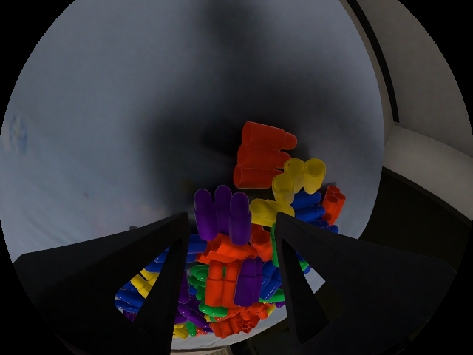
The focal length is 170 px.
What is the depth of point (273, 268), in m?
0.126
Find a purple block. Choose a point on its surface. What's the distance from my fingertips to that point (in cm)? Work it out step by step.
Where the fingertips would meet: at (232, 223), depth ~ 8.4 cm
Purple block: at (208, 214), depth ~ 10.3 cm
Ahead = object depth - fingertip depth = 10.3 - 8.4 = 1.9 cm
Right of the fingertips ~ -1.6 cm
Down from the fingertips ~ 0.0 cm
Distance = sqrt(ahead**2 + right**2 + down**2) = sqrt(1.9**2 + (-1.6)**2 + 0.0**2) = 2.5 cm
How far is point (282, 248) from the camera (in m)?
0.069
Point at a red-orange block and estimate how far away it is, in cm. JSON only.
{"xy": [261, 152], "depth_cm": 9.9}
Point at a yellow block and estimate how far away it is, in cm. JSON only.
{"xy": [307, 172], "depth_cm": 10.0}
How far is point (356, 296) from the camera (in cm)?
2.0
